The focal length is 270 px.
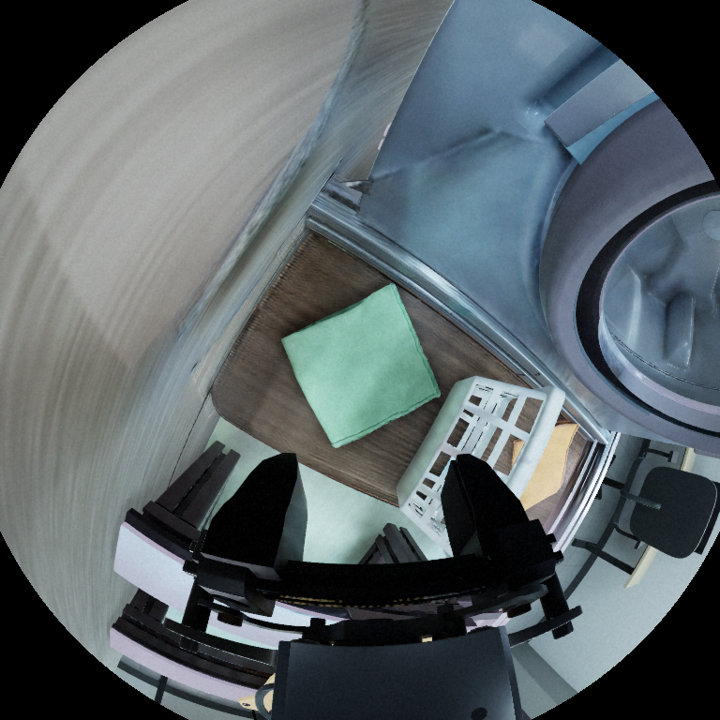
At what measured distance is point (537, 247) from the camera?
0.11m

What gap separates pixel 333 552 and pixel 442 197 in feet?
1.47

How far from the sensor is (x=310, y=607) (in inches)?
4.90

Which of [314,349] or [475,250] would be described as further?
[314,349]

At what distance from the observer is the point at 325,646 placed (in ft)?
0.06

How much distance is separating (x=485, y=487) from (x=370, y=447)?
0.16m

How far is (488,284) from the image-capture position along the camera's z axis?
166mm

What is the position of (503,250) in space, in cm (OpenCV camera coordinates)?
(7.9, -6.0, 12.8)

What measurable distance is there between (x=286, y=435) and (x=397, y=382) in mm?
99

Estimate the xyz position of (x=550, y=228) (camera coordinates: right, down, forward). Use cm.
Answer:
(7.6, -5.3, 8.2)

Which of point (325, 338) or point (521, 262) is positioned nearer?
point (521, 262)

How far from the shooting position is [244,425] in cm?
20.2

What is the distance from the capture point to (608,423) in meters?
0.22

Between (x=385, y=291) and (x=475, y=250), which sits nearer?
(x=475, y=250)

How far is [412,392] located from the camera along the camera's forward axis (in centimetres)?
22.4

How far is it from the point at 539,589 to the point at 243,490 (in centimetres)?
7.4

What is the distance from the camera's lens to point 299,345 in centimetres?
19.9
